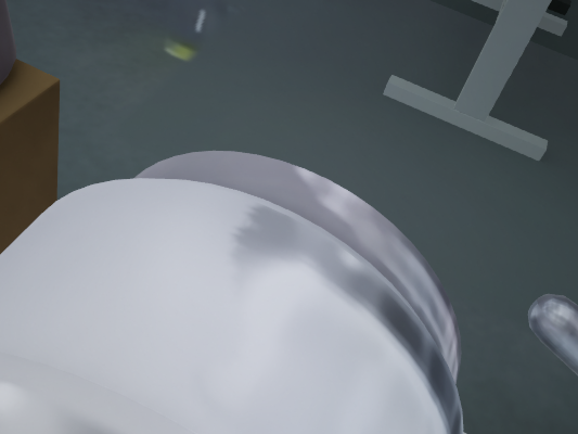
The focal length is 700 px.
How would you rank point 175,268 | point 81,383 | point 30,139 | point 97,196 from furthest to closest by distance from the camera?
point 30,139 → point 97,196 → point 175,268 → point 81,383

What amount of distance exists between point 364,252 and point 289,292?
0.03 metres

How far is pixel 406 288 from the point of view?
5.58 inches

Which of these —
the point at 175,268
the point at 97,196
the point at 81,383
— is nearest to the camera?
the point at 81,383

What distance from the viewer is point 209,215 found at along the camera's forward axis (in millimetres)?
127

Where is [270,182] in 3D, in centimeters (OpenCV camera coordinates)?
(-0.4, -0.7, 14.4)

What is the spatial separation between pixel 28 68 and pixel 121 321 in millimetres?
281

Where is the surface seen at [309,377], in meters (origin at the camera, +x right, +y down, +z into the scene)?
(0.003, 0.025, 0.110)

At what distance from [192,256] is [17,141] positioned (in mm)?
254

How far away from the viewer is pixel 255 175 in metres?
0.15

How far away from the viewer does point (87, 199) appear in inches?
5.45

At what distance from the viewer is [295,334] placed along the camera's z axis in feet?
0.37

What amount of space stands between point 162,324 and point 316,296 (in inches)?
1.09

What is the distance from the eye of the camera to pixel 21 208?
373 mm

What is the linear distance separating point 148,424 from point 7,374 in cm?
2.0

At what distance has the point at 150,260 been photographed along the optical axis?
0.12 meters

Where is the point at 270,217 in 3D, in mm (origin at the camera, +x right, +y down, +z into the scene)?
(-3, 0, 129)

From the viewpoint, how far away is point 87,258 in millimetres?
119

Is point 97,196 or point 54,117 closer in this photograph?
point 97,196

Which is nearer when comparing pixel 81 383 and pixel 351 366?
pixel 81 383

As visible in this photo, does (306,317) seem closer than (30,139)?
Yes

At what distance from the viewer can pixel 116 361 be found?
101 mm

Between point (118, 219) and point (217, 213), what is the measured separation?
0.059 ft
